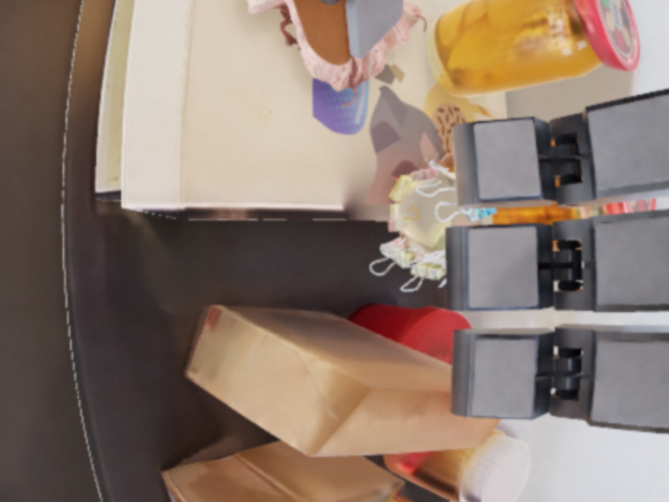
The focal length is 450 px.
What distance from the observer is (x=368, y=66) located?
0.792 feet

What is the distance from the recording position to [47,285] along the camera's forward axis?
1.047 feet

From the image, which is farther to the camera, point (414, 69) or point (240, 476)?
point (414, 69)

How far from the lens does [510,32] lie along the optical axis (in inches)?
9.40

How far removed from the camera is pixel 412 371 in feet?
0.71

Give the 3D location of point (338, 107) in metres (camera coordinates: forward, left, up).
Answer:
(0.258, -0.002, 0.085)

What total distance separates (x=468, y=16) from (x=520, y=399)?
0.810 ft

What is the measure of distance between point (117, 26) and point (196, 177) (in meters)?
0.12

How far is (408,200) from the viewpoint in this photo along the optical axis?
0.29 metres

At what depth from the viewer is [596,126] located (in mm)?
123

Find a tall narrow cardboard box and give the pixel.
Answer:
(279, 381)

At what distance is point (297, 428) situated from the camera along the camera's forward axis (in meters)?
0.17

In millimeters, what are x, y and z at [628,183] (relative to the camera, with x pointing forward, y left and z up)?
(116, -89, 20)

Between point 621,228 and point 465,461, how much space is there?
0.27 meters

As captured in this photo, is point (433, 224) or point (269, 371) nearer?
point (269, 371)

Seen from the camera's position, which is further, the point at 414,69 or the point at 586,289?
the point at 414,69

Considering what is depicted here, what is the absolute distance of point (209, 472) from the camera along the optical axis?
0.27 m

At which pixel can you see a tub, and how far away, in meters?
(421,241), 0.299 meters

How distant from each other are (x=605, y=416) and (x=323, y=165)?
0.19m
